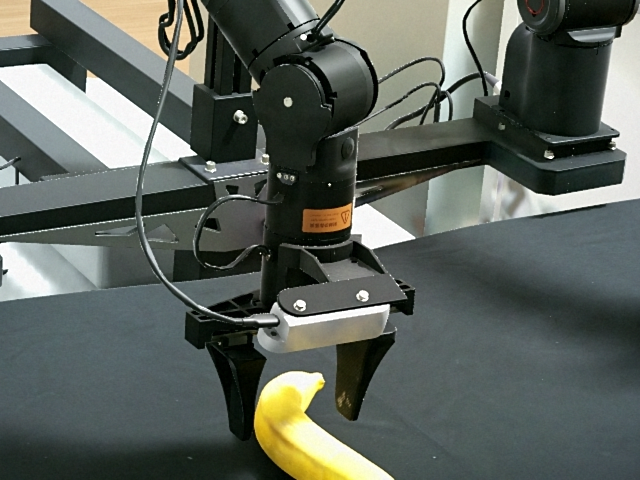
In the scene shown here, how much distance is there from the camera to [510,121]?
2.03m

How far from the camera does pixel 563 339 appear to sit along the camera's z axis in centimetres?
176.6

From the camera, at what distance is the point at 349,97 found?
1.44 metres

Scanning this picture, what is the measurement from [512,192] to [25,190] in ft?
4.07

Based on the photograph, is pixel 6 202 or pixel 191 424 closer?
pixel 191 424

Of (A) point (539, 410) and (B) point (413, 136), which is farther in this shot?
(B) point (413, 136)

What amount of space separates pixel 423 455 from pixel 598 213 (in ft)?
1.67

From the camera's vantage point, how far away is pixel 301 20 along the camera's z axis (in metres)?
1.44

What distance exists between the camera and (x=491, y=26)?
2.99 meters

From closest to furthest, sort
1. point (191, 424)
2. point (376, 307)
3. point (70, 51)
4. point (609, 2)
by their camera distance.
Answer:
point (376, 307)
point (191, 424)
point (609, 2)
point (70, 51)

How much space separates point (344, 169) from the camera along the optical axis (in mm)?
1452

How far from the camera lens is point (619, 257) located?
1.93 meters

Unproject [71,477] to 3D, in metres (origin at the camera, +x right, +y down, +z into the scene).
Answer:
(-0.164, 0.157, 1.501)

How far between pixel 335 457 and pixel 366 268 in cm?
12.9

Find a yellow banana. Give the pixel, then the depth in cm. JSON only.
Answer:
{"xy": [278, 413], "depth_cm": 153.6}

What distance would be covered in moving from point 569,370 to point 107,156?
0.61 metres

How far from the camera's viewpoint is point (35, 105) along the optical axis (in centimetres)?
227.0

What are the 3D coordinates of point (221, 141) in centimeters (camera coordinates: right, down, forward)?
(-8.3, -8.3, 191.4)
